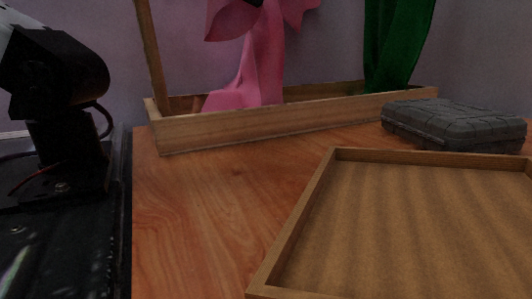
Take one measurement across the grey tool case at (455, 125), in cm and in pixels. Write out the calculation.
True size ~ 20.9 cm
Edge pixels: (381, 121), (526, 129)
Apparent size = sqrt((526 - 381)**2 + (129 - 121)**2) = 145 px
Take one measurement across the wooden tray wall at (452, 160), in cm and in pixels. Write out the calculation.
True size ~ 21.4 cm
Edge pixels: (335, 154), (525, 164)
Apparent size = sqrt((525 - 335)**2 + (164 - 154)**2) = 190 px
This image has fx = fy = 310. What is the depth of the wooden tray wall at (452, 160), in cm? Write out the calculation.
Distance = focal length * true size / apparent size = 310 * 21.4 / 190 = 34.9 cm
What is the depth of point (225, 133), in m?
0.474
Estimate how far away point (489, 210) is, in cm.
27.1
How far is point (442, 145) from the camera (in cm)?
40.3
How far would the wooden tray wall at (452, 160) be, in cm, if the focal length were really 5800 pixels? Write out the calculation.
Distance = focal length * true size / apparent size = 5800 * 21.4 / 190 = 653.3 cm
